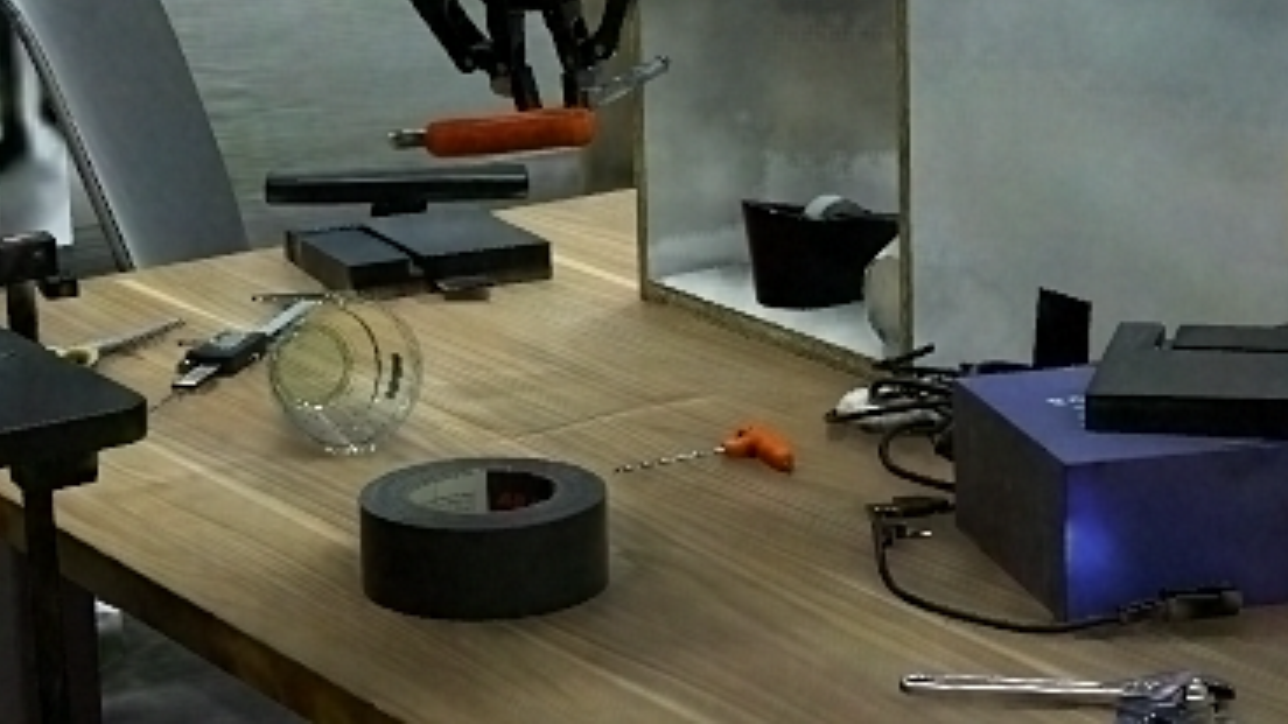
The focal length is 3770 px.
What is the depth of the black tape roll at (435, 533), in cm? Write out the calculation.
True span ≈ 12.6 cm
Edge pixels: (360, 540), (609, 540)
Apparent span = 609 − 360 = 249 px
Depth = focal length × true span ÷ apparent span = 3770 × 12.6 ÷ 249 = 190.8 cm
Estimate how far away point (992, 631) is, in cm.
183.0
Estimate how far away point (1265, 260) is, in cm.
236.7
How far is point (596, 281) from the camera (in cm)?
257.7
